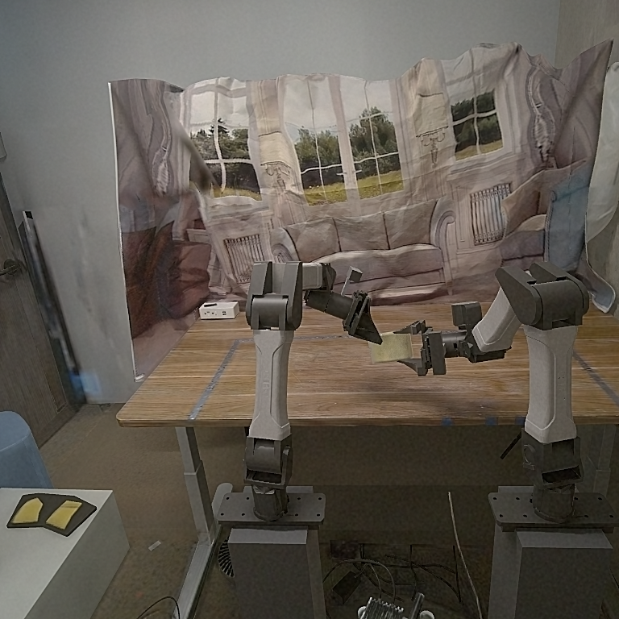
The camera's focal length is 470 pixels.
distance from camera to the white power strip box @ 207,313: 6.0 ft
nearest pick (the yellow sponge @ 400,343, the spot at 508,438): the yellow sponge @ 400,343
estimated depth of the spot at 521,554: 2.6 ft
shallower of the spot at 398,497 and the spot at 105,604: the spot at 105,604
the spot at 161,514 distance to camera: 6.8 ft
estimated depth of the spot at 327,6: 7.1 ft
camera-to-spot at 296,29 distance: 7.2 ft
